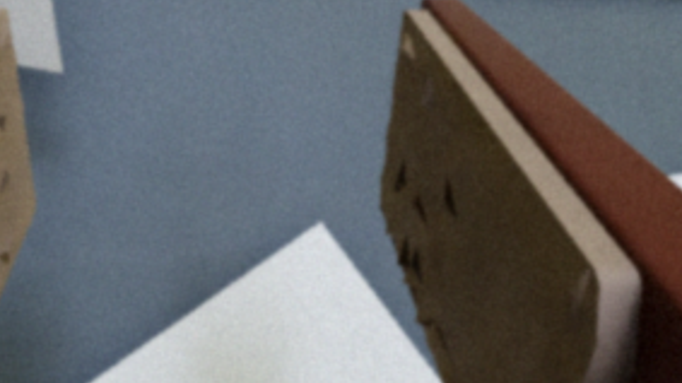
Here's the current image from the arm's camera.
What's the distance from my viewpoint to pixel <225, 215> (millimetres)? Digits only.
Answer: 144
Is pixel <143, 374> nearer to the camera than pixel <213, 136>, or the other way round?
Answer: pixel <143, 374>
Where along the depth axis is pixel <191, 307>, counting from the camera (millimetres)? Digits only.
Answer: 136
What's the depth to pixel <256, 314> (millimetres)? Digits only.
Answer: 138
